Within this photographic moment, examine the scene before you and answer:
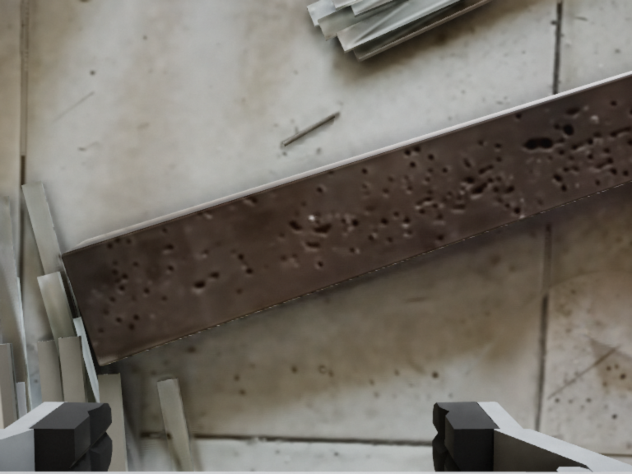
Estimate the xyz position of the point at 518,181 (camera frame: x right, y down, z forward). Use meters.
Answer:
(0.104, -0.028, 0.239)

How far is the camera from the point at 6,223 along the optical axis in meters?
0.27

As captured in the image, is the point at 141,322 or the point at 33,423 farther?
the point at 141,322

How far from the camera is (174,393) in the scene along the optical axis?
0.27 metres

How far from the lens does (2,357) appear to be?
262mm

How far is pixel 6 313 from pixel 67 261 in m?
0.07

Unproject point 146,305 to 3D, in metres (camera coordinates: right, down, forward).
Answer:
(-0.088, 0.036, 0.242)

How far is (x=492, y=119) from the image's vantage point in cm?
23.8

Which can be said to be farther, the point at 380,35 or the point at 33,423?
the point at 380,35

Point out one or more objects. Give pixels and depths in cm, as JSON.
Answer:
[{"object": "metal strip", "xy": [338, 19], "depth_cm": 26.1}, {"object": "grey strip", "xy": [178, 434], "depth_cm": 27.1}, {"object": "dark brown beam", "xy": [141, 277], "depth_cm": 24.1}]

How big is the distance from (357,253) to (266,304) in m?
0.05

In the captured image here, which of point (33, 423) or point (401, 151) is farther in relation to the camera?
point (401, 151)

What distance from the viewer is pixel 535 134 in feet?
0.78

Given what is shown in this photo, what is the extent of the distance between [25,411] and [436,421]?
0.844 feet

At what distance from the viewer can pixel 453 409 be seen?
0.11 metres

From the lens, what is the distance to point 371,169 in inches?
9.40

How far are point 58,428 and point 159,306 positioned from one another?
0.15 metres

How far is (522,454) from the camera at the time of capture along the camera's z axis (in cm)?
9.0
